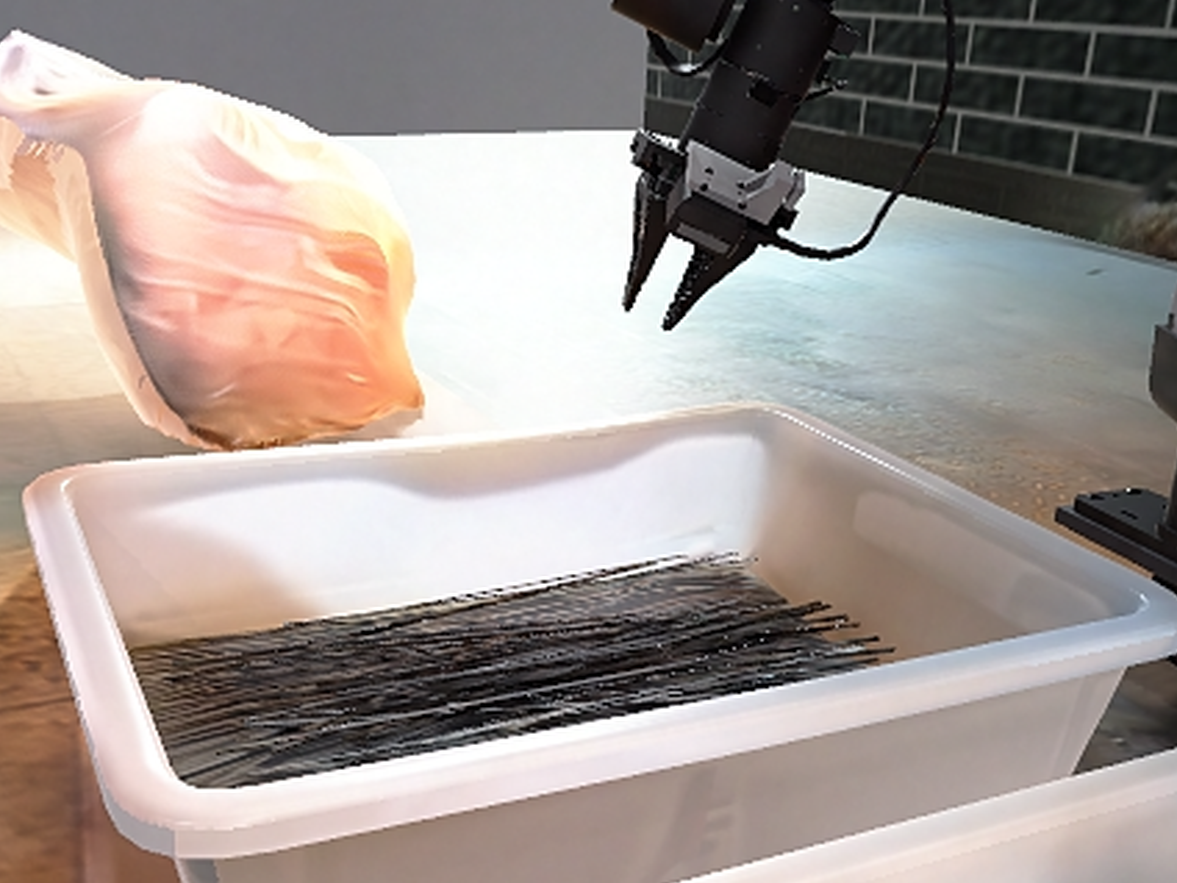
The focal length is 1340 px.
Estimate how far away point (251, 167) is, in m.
1.007
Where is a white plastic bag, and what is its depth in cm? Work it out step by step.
Pixel: (309, 284)
Edges: (136, 412), (239, 100)
Size in the image = sqrt((239 - 136)^2 + (412 - 100)^2) = 329 px
Real size: about 25.0 cm
Depth = focal length * real size / size in the image = 1340 * 25.0 / 329 = 101.8 cm
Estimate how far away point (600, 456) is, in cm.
71.3
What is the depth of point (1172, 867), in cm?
41.3
